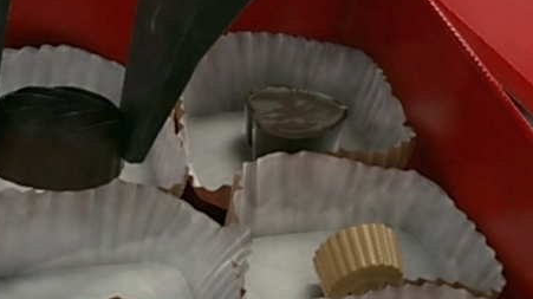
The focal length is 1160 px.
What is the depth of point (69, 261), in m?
0.337
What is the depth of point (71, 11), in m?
0.382
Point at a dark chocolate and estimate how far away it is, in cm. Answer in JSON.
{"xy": [84, 143], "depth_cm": 27.7}
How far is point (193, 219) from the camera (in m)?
0.350
